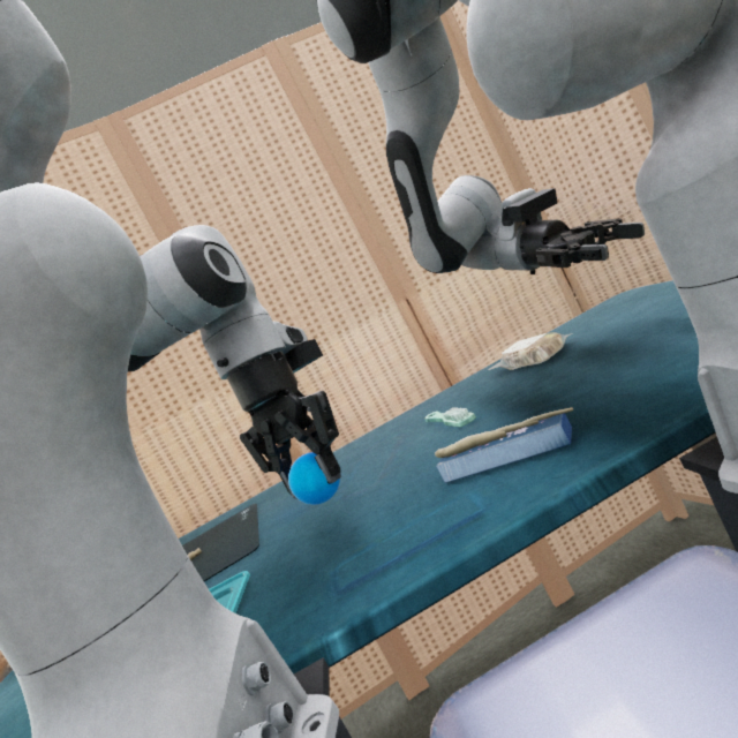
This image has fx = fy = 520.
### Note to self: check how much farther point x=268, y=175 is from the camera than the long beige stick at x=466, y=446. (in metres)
Approx. 0.703 meters

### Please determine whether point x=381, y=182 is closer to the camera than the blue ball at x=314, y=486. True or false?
False

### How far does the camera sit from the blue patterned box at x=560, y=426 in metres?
Approx. 0.568 meters

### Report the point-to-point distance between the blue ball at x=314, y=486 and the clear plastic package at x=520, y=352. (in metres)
Approx. 0.566 meters

